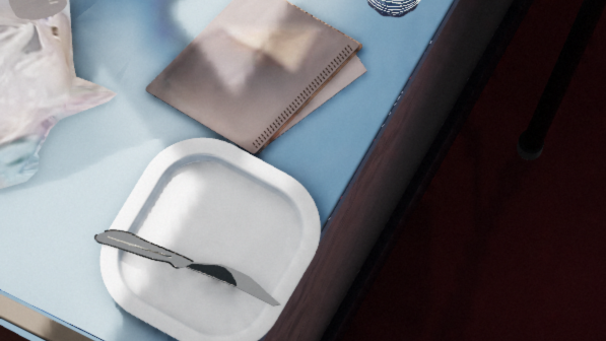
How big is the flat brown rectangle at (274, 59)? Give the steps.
Actual size ~ 16.2 cm
Edge pixels: (207, 127), (317, 18)
Size in the image = sqrt((317 - 207)**2 + (127 - 18)**2) = 155 px
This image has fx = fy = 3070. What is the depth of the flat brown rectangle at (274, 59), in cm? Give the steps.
Depth = focal length * actual size / size in the image = 3070 * 16.2 / 155 = 320.9 cm
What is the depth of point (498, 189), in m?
3.80
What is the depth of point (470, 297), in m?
3.75
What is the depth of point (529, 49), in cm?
386.8
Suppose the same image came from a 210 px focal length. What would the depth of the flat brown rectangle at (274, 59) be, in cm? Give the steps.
Depth = focal length * actual size / size in the image = 210 * 16.2 / 155 = 21.9 cm
